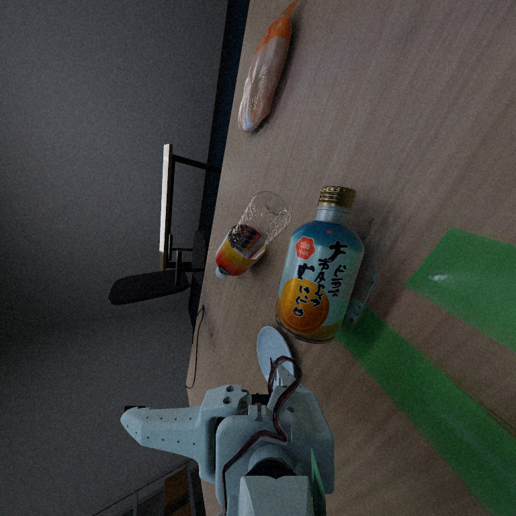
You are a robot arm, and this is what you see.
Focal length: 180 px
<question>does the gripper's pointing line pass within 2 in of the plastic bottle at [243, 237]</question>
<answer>no</answer>
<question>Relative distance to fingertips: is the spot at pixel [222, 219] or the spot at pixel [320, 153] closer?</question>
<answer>the spot at pixel [320, 153]</answer>
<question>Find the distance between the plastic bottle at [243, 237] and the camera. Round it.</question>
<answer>about 10 in</answer>
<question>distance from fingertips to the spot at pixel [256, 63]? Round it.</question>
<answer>about 17 in</answer>
